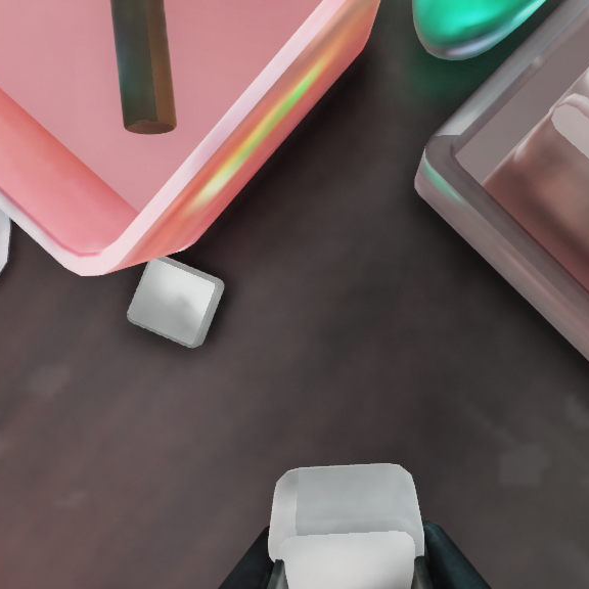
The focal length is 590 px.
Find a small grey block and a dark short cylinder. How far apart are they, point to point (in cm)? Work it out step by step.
Small grey block: at (163, 291), depth ≈ 15.2 cm
Dark short cylinder: at (135, 26), depth ≈ 14.2 cm
Difference in the image plane ≈ 6.4 cm
Depth difference = 15.2 - 14.2 = 1.0 cm
Total distance = √(difference in the image plane² + depth difference²) = √(6.4² + 1.0²) = 6.5 cm
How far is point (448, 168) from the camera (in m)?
0.115
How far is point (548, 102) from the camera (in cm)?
14.8
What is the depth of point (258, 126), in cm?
11.8
